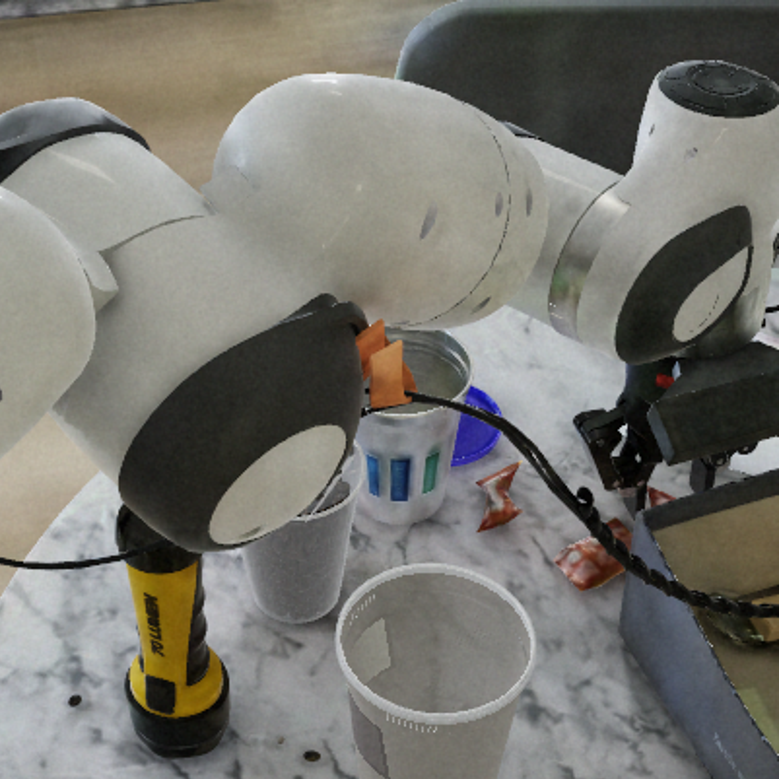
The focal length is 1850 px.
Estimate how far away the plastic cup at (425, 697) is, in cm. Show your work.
Physical span: about 10.1 cm
Edges: (347, 697), (518, 697)
Apparent span = 518 - 347 = 171 px
Distance = focal length * physical span / apparent span = 1850 * 10.1 / 171 = 109.3 cm
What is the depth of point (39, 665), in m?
1.25
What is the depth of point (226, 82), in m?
3.05
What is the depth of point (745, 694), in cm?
118.9
